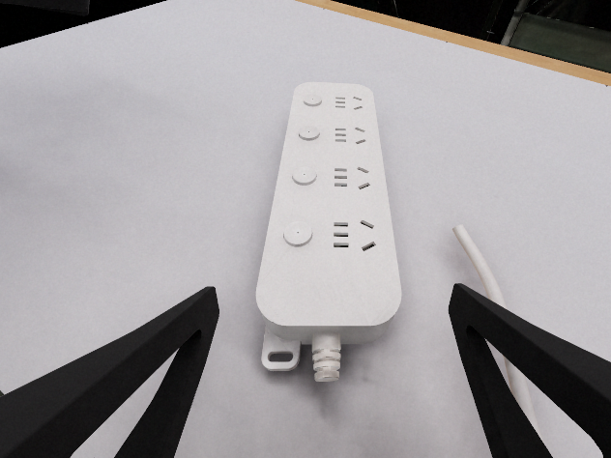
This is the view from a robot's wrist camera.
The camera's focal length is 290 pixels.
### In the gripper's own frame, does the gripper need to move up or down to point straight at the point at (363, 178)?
To aim directly at the point at (363, 178), the end effector must shift, in its own frame, up.

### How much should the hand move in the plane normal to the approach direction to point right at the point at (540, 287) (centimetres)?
It's 12.3 cm right and 4.0 cm down in the gripper's frame.

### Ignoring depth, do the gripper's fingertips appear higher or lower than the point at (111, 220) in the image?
In the image, the gripper's fingertips appear lower than the point at (111, 220).

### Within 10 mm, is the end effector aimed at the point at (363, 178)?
No

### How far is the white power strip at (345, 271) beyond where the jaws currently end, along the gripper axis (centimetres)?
Estimated 2.7 cm.

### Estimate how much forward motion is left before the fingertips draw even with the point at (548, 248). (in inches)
2.7 in forward.

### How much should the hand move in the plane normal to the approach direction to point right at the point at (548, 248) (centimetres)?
The sideways and vertical offset from the gripper's axis to the point at (548, 248) is 14.1 cm right and 3.0 cm down.

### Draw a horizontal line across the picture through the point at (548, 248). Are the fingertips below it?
Yes.

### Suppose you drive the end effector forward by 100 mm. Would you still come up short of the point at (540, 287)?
No

